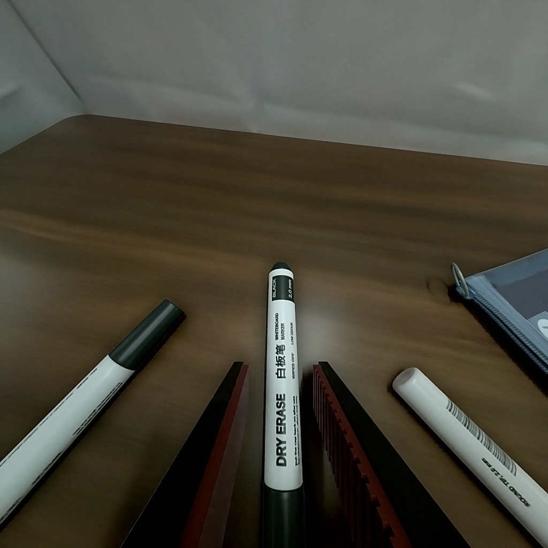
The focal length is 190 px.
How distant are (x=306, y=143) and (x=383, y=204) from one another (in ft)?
0.431

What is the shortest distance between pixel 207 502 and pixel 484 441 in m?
0.115

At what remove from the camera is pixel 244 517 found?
8.0 cm

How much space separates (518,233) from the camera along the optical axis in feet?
0.540

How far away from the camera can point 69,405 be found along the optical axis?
3.36 inches

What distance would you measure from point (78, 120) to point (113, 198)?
207mm

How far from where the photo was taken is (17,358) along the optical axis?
111 millimetres

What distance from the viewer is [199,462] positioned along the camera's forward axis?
0.043m

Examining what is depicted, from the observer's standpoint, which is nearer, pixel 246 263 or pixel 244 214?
pixel 246 263

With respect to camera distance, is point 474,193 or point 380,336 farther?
point 474,193

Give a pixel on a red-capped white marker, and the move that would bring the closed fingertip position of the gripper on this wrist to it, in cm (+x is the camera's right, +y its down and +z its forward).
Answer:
(522,489), offset (9.3, 2.9, -1.8)

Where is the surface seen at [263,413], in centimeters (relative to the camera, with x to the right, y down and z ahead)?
(-0.5, 7.2, 9.8)

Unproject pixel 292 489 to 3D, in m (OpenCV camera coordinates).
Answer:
(0.007, 0.083, 0.073)

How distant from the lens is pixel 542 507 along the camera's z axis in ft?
0.233

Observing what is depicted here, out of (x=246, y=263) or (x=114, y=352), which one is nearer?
(x=114, y=352)

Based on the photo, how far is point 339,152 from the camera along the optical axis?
0.230 m

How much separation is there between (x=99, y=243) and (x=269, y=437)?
18.6cm

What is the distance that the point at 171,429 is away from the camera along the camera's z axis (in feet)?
0.311
